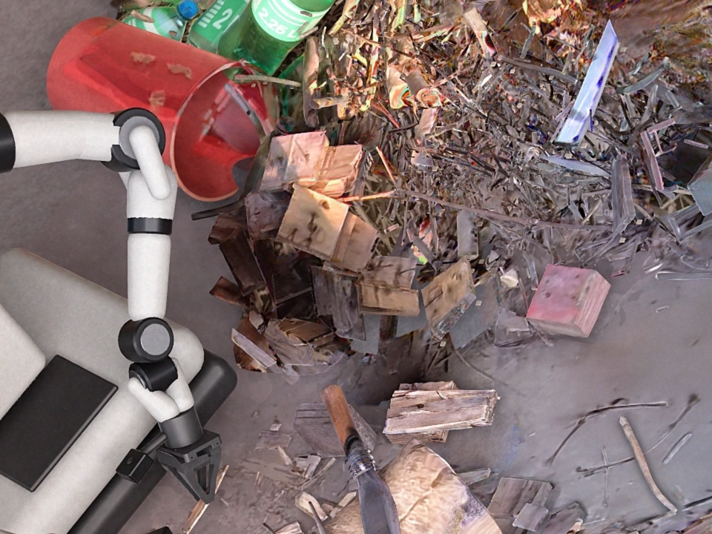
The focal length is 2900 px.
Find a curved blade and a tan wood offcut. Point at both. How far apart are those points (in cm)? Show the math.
Curved blade: pixel (380, 498), depth: about 391.6 cm
Tan wood offcut: pixel (304, 226), depth: about 424.9 cm
Difference across the image: about 38.7 cm
Depth difference = 424.9 - 391.6 = 33.3 cm
Distance = sqrt(difference across the image^2 + depth difference^2) = sqrt(38.7^2 + 33.3^2) = 51.1 cm
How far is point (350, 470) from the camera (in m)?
3.956
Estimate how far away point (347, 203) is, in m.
4.277
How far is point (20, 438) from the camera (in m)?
4.228
